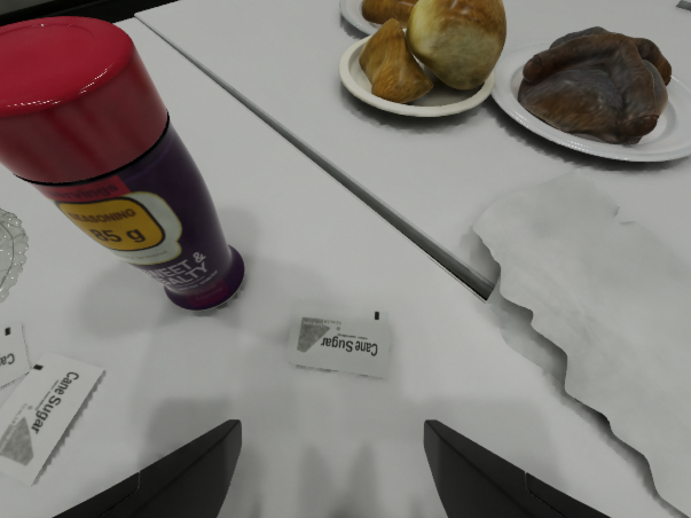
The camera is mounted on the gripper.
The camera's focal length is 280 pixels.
Operator: Which object lies further away from the lens, the white sachet at pixel (312, 344) or the dark brown bread at pixel (630, 70)?
Robot: the dark brown bread
Operator: For this image, determine the depth of the golden bread at pixel (462, 20). A rough figure will do.
Robot: 23 centimetres
Operator: Given the spot at pixel (627, 144) and the spot at pixel (649, 434), return the one farther from the camera.
Robot: the spot at pixel (627, 144)
Operator: Which one is closer up, the spot at pixel (659, 182) or the spot at pixel (298, 512)?
Robot: the spot at pixel (298, 512)
Operator: Is the spot at pixel (662, 220) further back in the scene than the spot at pixel (419, 486)?
Robot: yes
Operator: Estimate the distance from the camera to the spot at pixel (408, 167). A rough figure will do.
Robot: 24 centimetres
Operator: Could you tell me how far apart the dark brown bread at pixel (630, 70) and the white sachet at pixel (312, 344) really are? A rough figure will do.
Robot: 32 centimetres
